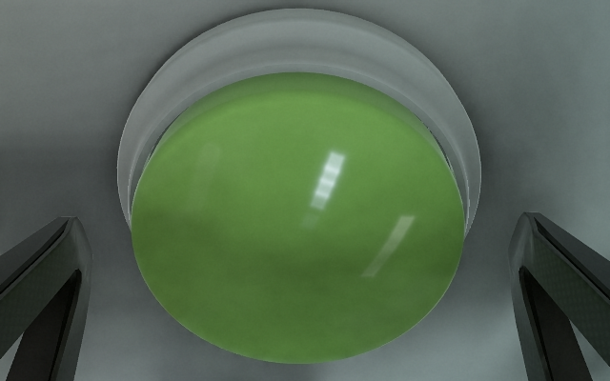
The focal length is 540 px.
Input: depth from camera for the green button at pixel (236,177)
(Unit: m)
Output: 0.100 m.
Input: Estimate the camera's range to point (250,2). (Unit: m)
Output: 0.115 m.
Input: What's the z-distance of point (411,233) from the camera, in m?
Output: 0.106 m.
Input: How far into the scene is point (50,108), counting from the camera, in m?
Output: 0.128 m.
